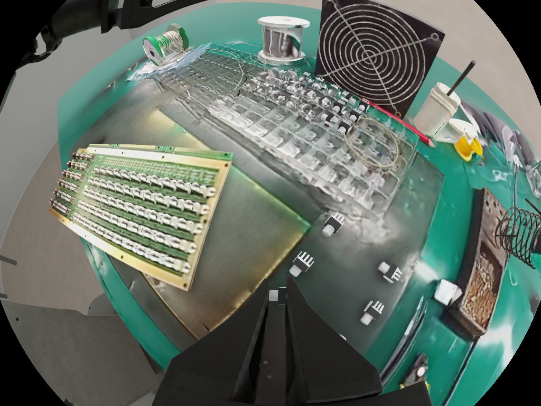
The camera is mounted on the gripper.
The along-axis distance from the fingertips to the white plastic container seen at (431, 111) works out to 4.0 inches.
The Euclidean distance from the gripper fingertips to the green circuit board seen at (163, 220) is 3.5 inches.
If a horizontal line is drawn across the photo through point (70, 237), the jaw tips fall below it.
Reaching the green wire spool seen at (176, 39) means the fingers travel 7.4 inches to the left, 10.5 inches up and 9.1 inches forward.
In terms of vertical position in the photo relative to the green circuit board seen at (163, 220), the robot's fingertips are further down.
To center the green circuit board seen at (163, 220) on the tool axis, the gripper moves 3.2 inches to the left and 1.1 inches up.
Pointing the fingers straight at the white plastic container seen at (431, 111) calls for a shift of 6.4 inches to the right and 4.8 inches up.
